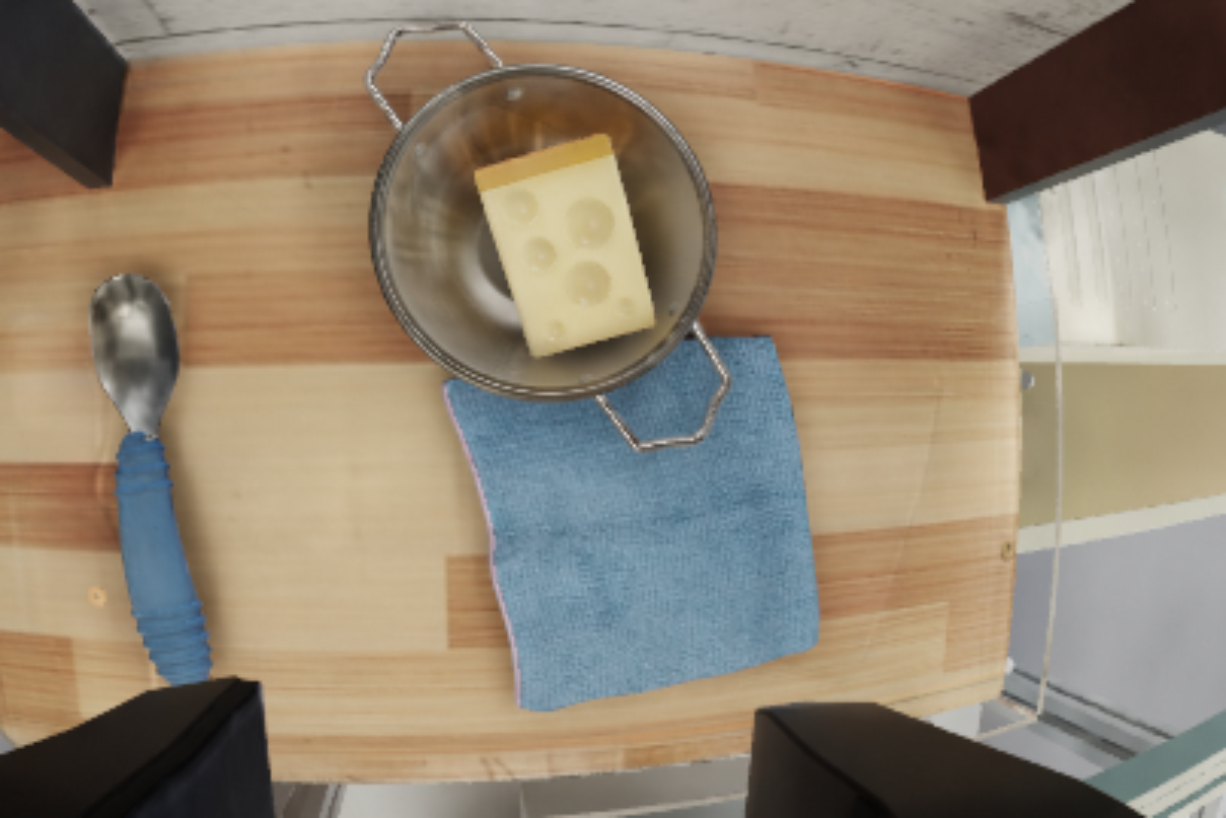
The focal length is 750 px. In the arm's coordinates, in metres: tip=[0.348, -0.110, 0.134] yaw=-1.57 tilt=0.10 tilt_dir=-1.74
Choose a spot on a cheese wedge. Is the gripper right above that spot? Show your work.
Cheese wedge: at (567, 205)
Where the gripper would land: (472, 542)
Error right in the image ≈ 0.024 m
Error up in the image ≈ 0.095 m
Image right, in the arm's axes = (cos(yaw), sin(yaw)) = (cos(-1.57), sin(-1.57)) = (0.001, -1.000)
Image up, in the arm's axes = (-sin(yaw), cos(yaw)) = (1.000, 0.001)
Move = error right × image right + error up × image up = 0.024 × (0.001, -1.000) + 0.095 × (1.000, 0.001) = (0.095, -0.024) m
New position = tip + move = (0.348, -0.110) + (0.095, -0.024) = (0.443, -0.134) m
Length of the move = √(0.095² + (-0.024)²) = 0.098 m
Lined up (within 0.02 m)? 0.098 ≥ 0.02, so no
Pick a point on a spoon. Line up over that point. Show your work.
Spoon: at (150, 372)
Where the gripper would land: (472, 542)
Error right in the image ≈ -0.102 m
Error up in the image ≈ 0.052 m
Image right, in the arm's axes = (cos(yaw), sin(yaw)) = (cos(-1.57), sin(-1.57)) = (0.001, -1.000)
Image up, in the arm's axes = (-sin(yaw), cos(yaw)) = (1.000, 0.001)
Move = error right × image right + error up × image up = -0.102 × (0.001, -1.000) + 0.052 × (1.000, 0.001) = (0.052, 0.102) m
New position = tip + move = (0.348, -0.110) + (0.052, 0.102) = (0.400, -0.008) m
Length of the move = √(0.052² + 0.102²) = 0.114 m
Lined up to begin with (within 0.02 m)? 0.114 ≥ 0.02, so no
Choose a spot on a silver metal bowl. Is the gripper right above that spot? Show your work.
Silver metal bowl: at (470, 120)
Where the gripper would land: (472, 542)
Error right in the image ≈ -0.002 m
Error up in the image ≈ 0.126 m
Image right, in the arm's axes = (cos(yaw), sin(yaw)) = (cos(-1.57), sin(-1.57)) = (0.001, -1.000)
Image up, in the arm's axes = (-sin(yaw), cos(yaw)) = (1.000, 0.001)
Move = error right × image right + error up × image up = -0.002 × (0.001, -1.000) + 0.126 × (1.000, 0.001) = (0.126, 0.002) m
New position = tip + move = (0.348, -0.110) + (0.126, 0.002) = (0.474, -0.108) m
Length of the move = √(0.126² + 0.002²) = 0.126 m
Lined up (within 0.02 m)? 0.126 ≥ 0.02, so no
